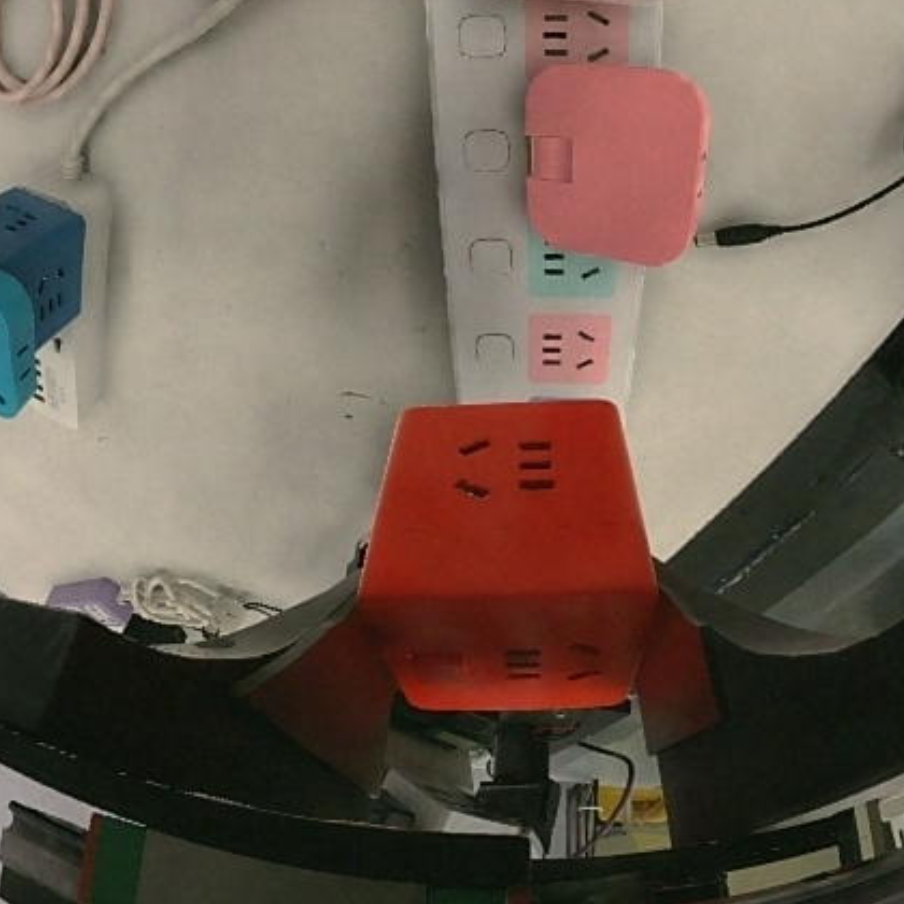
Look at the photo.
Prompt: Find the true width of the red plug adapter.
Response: approximately 5.7 centimetres

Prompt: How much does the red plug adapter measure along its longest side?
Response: approximately 8.0 centimetres

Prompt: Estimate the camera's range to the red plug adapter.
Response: approximately 10.4 centimetres

